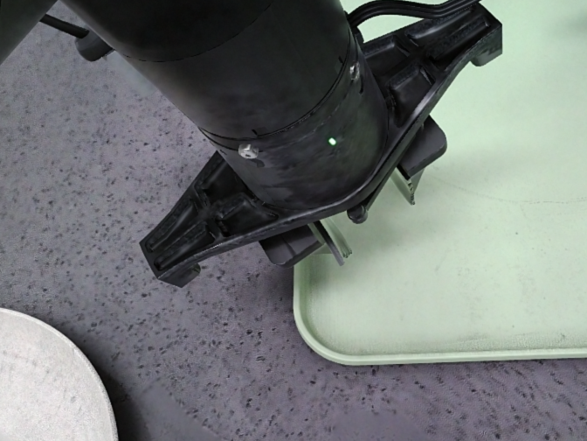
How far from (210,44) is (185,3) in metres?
0.011

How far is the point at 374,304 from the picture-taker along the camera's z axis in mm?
329

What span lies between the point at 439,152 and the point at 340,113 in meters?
0.072

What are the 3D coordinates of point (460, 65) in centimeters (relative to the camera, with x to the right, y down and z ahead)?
(6.2, -5.7, 20.8)

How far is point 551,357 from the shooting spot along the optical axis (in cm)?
29.3

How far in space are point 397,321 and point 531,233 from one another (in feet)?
0.335

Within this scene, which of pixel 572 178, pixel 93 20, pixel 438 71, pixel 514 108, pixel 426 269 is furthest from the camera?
pixel 514 108

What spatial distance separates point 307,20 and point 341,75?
27 mm

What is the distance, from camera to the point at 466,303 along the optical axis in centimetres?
32.4

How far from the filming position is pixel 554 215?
34.8 cm

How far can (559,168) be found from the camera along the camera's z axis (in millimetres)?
367

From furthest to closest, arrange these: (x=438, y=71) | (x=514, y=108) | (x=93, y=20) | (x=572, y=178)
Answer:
(x=514, y=108)
(x=572, y=178)
(x=438, y=71)
(x=93, y=20)

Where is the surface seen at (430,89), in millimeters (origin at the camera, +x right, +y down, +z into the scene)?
(50, -48, 207)

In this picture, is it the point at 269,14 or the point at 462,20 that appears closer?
the point at 269,14

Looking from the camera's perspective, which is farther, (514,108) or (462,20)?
(514,108)

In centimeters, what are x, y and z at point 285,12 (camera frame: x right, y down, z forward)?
(-0.2, -4.7, 13.1)

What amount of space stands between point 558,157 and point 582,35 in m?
0.126

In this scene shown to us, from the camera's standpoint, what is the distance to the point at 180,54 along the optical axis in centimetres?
12.9

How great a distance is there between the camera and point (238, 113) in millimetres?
152

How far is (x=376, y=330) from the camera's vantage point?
321 millimetres

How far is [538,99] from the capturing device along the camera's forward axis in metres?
0.400

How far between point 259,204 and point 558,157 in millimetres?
244

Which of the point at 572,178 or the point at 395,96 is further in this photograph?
the point at 572,178
